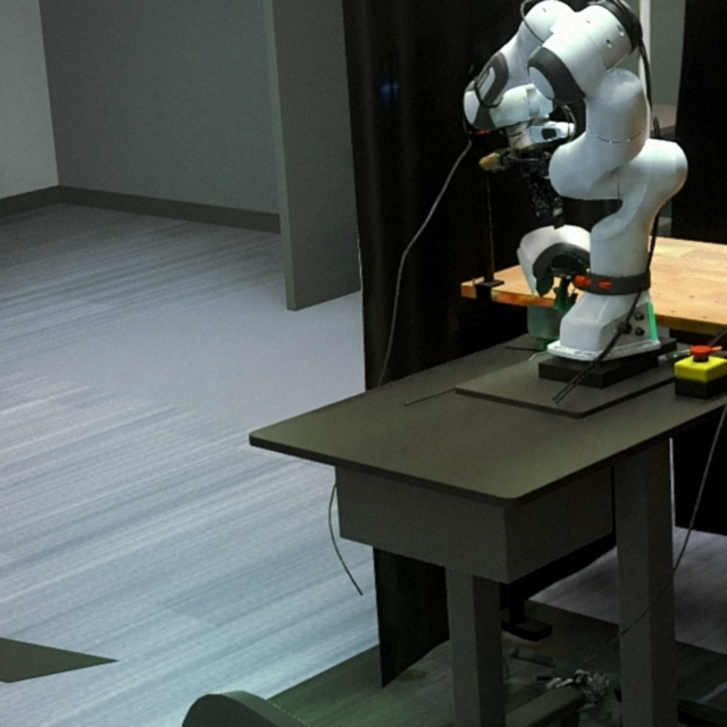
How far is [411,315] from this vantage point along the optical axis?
4.614 m

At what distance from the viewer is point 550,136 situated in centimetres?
407.1

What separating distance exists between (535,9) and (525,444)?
778mm

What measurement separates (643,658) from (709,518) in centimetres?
173.9

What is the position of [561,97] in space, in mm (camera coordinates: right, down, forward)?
(346, -465, 3617)

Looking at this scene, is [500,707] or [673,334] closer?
[500,707]

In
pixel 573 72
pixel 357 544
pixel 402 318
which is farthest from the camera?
pixel 357 544

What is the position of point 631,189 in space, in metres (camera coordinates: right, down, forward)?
(0.498, -0.325, 3.860)

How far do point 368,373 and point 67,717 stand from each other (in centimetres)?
103.4

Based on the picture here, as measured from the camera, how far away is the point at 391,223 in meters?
4.508

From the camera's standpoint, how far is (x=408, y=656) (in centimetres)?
474.9

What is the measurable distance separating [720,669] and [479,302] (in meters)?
0.984

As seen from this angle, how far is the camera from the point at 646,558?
145.57 inches

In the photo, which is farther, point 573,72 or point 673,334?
point 673,334

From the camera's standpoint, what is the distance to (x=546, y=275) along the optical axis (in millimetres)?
4132

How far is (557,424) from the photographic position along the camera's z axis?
3699 mm

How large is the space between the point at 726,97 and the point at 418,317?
1017mm

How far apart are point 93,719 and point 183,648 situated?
40.6cm

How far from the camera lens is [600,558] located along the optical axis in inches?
210.42

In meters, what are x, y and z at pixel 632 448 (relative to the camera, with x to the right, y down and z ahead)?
(0.461, 0.145, 3.558)

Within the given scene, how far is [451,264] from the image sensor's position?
185.34 inches

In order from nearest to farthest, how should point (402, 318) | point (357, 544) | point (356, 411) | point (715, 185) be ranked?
1. point (356, 411)
2. point (402, 318)
3. point (715, 185)
4. point (357, 544)

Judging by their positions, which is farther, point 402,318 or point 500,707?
point 402,318
